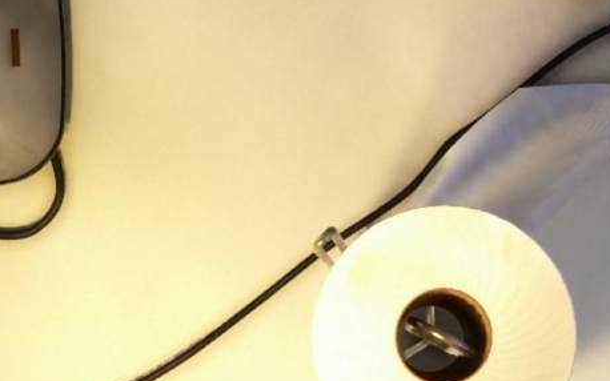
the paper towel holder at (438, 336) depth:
66.4 cm
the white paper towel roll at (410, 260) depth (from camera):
66.2 cm
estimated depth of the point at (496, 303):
65.8 cm
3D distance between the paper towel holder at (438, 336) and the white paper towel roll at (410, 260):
3.5 cm
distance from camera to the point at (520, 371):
65.4 cm
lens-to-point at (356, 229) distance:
94.6 cm
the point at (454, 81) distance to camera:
95.8 cm
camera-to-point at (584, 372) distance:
93.3 cm
